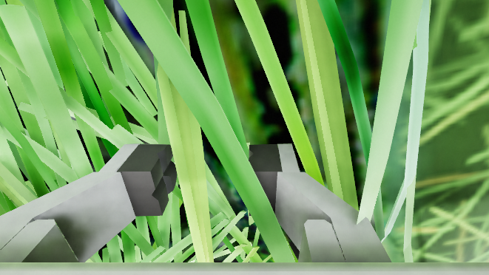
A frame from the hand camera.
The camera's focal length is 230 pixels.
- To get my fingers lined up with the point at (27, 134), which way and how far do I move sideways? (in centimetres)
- left 8.2 centimeters
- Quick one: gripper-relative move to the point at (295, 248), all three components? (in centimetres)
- right 3.7 centimeters, down 6.3 centimeters, forward 0.7 centimeters
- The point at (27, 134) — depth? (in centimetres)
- 9.8 centimeters
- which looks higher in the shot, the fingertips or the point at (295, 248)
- the fingertips
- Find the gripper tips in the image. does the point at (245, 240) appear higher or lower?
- lower
